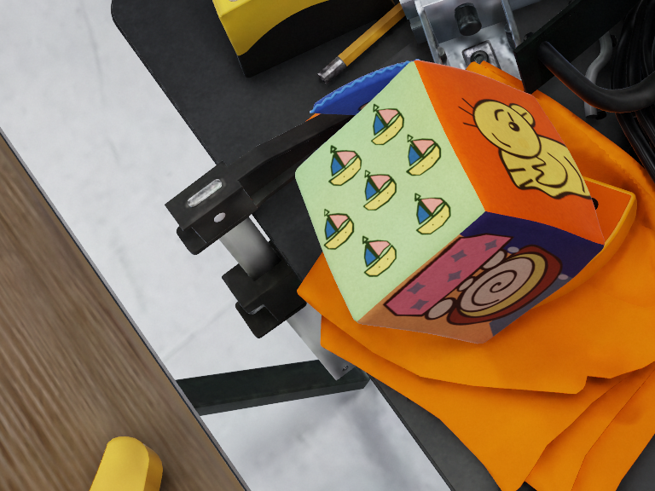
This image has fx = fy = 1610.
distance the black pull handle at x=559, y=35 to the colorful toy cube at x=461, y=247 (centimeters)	13.2
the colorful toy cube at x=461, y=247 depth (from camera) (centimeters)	60.1
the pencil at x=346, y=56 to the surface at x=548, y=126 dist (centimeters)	14.1
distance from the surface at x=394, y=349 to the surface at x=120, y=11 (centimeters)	24.7
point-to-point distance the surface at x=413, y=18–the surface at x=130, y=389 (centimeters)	21.7
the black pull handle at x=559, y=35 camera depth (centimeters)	68.4
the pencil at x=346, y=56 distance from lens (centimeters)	76.7
